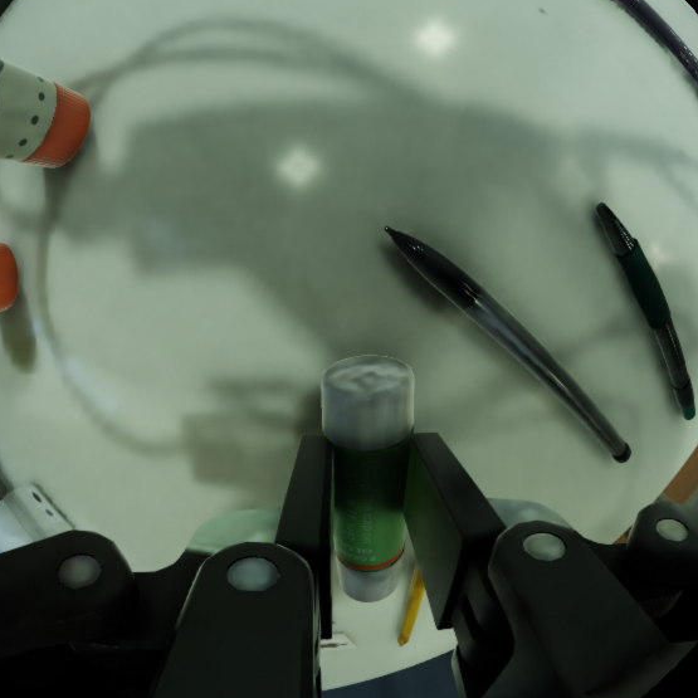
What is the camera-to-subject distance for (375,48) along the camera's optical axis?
0.206 feet

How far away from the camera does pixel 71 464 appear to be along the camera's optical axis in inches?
3.99

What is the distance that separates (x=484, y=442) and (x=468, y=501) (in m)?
0.07

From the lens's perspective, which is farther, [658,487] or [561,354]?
[658,487]

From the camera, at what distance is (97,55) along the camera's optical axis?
0.05 meters

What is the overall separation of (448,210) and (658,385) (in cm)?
13.1

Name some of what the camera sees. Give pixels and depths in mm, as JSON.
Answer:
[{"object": "black mesh pen holder", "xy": [0, 491], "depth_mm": 101}]

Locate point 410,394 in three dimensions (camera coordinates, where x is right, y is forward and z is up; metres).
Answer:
(0.012, 0.062, -0.009)

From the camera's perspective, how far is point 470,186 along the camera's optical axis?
77 mm

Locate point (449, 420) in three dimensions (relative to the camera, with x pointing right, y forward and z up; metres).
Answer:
(0.032, 0.099, -0.023)

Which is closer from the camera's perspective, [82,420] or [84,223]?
[84,223]

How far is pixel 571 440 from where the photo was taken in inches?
4.22

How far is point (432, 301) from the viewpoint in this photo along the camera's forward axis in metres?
0.09

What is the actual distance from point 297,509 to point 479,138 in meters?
0.10

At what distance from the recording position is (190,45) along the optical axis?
58 mm

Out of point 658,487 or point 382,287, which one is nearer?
point 382,287

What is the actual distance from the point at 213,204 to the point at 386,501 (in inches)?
3.31

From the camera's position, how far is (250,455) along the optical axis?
0.328ft
